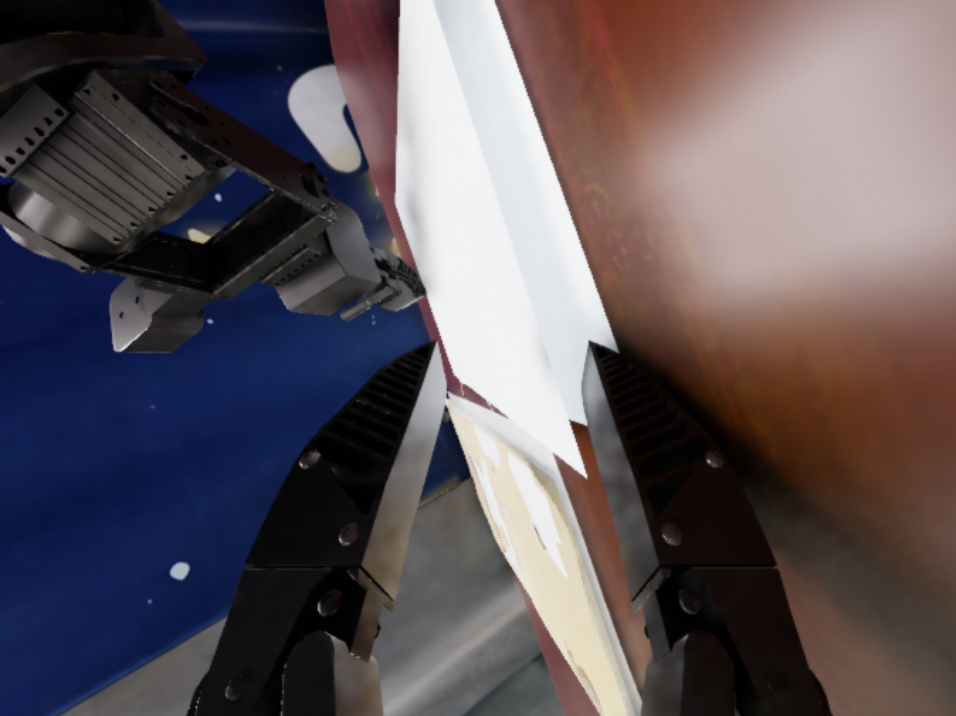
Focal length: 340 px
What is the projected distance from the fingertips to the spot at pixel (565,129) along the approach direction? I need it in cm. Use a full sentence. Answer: Along where the gripper points, the separation between its tips and the spot at pixel (565,129) is 3.2 cm.
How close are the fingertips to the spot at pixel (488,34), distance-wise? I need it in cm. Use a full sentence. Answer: The distance from the fingertips to the spot at pixel (488,34) is 11.7 cm.
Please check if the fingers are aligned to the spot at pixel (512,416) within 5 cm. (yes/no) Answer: no
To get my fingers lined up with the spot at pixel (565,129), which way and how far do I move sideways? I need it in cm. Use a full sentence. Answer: The off-center distance of the spot at pixel (565,129) from the gripper centerline is 1.6 cm to the right.
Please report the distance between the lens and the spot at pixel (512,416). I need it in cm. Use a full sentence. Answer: The range from the camera to the spot at pixel (512,416) is 19.9 cm.
